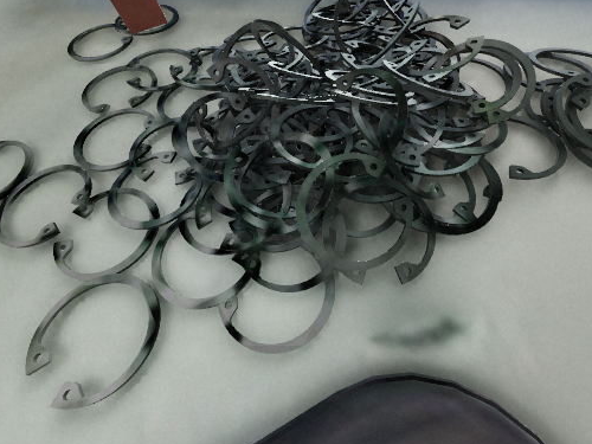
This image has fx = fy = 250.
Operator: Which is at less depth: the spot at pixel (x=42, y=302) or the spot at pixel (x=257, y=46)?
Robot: spot at pixel (x=42, y=302)
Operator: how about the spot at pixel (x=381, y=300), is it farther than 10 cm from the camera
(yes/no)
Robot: no
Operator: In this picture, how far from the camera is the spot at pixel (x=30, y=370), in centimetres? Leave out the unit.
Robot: 6.9
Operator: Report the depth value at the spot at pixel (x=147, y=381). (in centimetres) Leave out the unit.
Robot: 6.7
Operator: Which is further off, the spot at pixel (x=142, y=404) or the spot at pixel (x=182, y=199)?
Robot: spot at pixel (x=182, y=199)
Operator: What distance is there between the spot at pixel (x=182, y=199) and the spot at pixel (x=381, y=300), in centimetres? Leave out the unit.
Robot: 7.6
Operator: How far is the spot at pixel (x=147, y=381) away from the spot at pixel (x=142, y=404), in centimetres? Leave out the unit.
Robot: 0.5
